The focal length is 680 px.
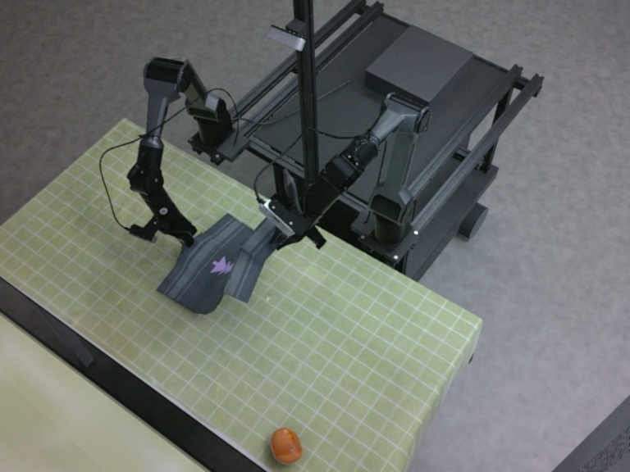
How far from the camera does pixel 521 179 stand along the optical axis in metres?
2.824

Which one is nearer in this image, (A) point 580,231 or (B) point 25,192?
(A) point 580,231

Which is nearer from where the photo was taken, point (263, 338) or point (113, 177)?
point (263, 338)

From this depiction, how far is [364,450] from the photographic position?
149.0 centimetres

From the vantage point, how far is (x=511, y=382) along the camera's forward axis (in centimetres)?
234.6

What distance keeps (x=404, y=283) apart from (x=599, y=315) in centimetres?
112.2

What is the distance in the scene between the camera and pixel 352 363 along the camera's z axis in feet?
5.258

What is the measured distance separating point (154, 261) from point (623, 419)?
45.15 inches

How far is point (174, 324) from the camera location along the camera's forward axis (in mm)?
1671

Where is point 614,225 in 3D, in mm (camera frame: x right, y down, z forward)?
(1181, -41, 2687)

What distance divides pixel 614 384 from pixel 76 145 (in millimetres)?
2362

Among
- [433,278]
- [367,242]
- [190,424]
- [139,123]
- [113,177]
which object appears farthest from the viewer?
[139,123]

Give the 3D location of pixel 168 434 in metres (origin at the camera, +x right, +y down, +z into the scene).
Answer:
(-0.491, 0.667, 2.279)

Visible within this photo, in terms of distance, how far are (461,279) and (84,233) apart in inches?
55.21

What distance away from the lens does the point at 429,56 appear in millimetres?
2095

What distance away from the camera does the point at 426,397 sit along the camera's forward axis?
1.552 metres

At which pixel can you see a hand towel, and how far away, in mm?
[201,288], 1715 mm

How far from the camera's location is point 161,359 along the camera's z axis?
1.622 metres
